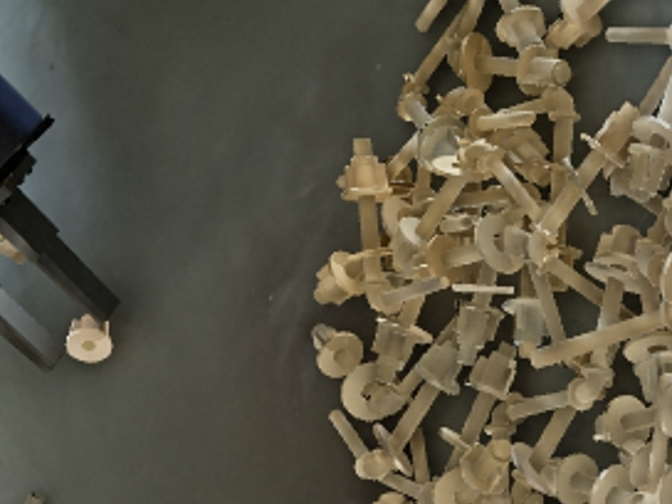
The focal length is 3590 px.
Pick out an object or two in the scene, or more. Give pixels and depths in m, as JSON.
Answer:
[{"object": "beige plastic connector", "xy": [549, 357], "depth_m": 1.593}]

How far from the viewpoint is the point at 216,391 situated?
5.996 ft

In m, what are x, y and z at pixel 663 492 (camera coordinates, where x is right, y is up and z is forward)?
(0.140, -0.103, 1.534)

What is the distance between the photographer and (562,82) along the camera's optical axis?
1672 millimetres

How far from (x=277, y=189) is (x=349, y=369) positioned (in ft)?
0.467

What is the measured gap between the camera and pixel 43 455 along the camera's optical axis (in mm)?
1927

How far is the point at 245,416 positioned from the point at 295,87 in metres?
0.172

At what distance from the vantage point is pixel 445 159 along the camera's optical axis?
167.5 cm

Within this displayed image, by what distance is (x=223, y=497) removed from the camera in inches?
70.93

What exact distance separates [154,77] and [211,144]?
7.3 cm

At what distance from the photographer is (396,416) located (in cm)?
171.7

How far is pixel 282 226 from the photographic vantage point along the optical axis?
182.0 centimetres

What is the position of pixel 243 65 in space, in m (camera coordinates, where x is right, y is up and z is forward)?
(-0.048, 0.098, 1.878)

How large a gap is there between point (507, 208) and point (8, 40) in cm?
49.3

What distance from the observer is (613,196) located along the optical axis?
5.383ft
